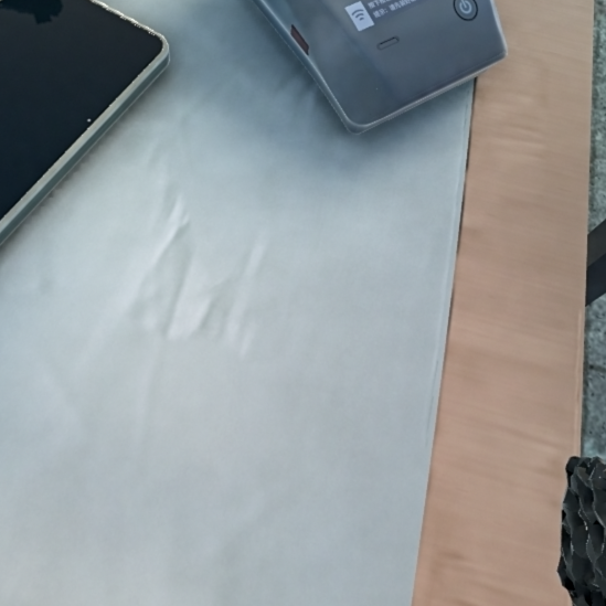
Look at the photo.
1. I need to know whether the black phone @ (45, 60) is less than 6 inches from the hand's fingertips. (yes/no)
no
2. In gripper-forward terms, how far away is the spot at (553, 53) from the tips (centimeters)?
23.6 centimeters
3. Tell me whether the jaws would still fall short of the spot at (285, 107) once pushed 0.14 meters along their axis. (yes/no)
yes
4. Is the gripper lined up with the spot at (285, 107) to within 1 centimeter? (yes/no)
no
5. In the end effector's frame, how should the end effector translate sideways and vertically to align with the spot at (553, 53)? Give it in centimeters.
14.1 centimeters to the right and 3.8 centimeters up
